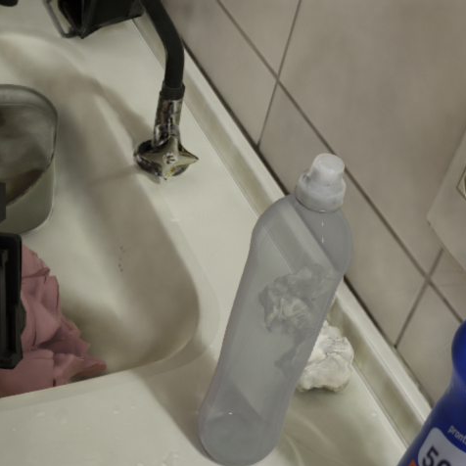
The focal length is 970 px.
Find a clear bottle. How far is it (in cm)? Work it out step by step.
Pixel: (263, 314)
Opposite edges: (229, 318), (314, 347)
Apparent span = √((314 - 229)² + (347 - 318)²) = 90 px
Actual span ≈ 5.7 cm
Depth = focal length × actual span / apparent span = 970 × 5.7 / 90 = 61.4 cm
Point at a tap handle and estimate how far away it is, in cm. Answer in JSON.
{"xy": [175, 153], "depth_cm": 87.4}
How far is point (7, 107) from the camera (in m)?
1.023
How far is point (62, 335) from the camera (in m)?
0.823
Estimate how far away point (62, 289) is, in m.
0.912
